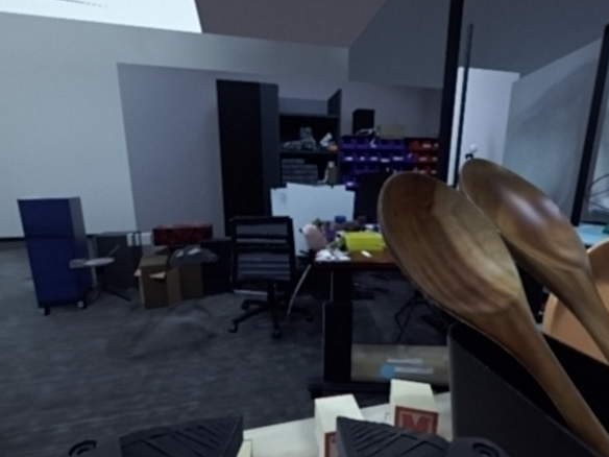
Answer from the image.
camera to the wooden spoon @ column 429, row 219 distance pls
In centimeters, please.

The wooden spoon @ column 429, row 219 sits 14.4 centimeters from the camera.

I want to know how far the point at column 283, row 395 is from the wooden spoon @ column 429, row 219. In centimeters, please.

A straight line from the point at column 283, row 395 to the wooden spoon @ column 429, row 219 would be 153.7 centimeters long.

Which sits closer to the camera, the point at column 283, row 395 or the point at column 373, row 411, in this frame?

Between the point at column 283, row 395 and the point at column 373, row 411, the one that comes first in depth is the point at column 373, row 411.

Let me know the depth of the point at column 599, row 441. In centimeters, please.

From the viewpoint of this photo, the point at column 599, row 441 is 9.3 centimeters away.

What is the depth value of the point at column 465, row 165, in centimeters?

The point at column 465, row 165 is at a depth of 19.4 centimeters.

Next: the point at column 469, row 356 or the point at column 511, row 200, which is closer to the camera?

Looking at the point at column 469, row 356 and the point at column 511, row 200, the camera sits closer to the point at column 469, row 356.

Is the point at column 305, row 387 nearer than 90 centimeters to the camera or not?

Nope.

